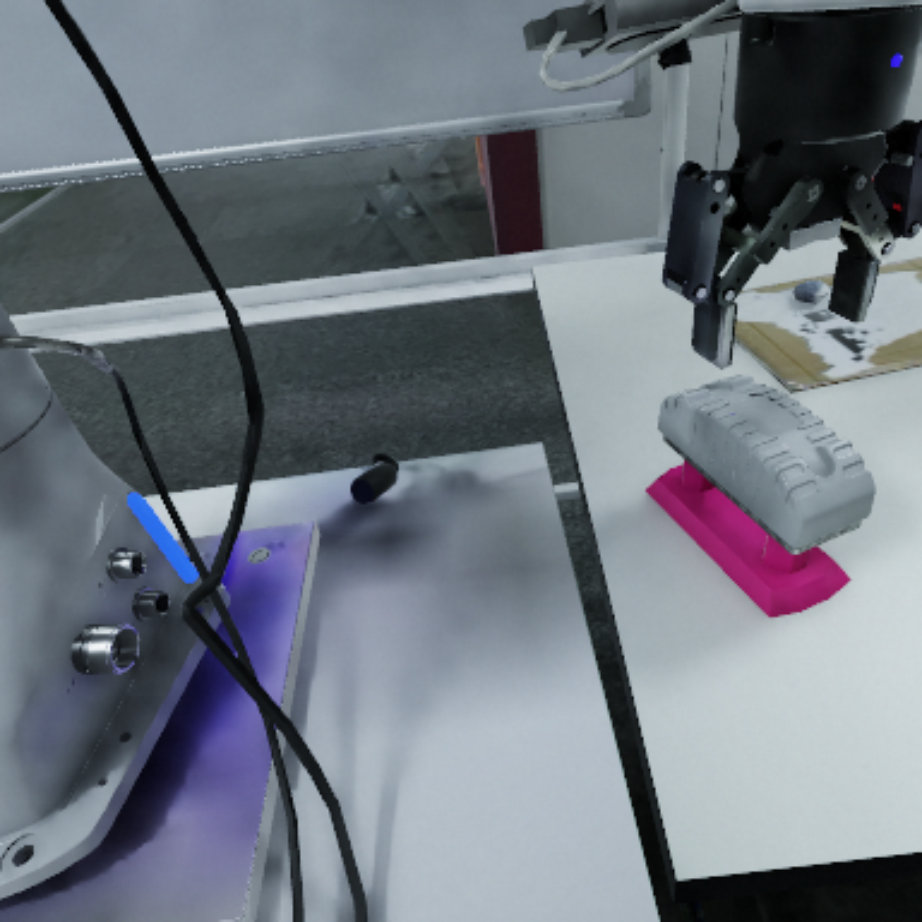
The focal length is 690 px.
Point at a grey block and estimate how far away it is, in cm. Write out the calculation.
Pixel: (750, 452)
Endpoints: (695, 386), (854, 528)
Size in the image = √((854 − 695)² + (528 − 386)²) = 213 px
Physical size ≈ 13.0 cm
Depth = focal length × physical size ÷ size in the image = 690 × 13.0 ÷ 213 = 42.1 cm
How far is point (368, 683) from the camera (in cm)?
39.6
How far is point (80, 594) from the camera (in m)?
0.327
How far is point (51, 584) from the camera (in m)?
0.316
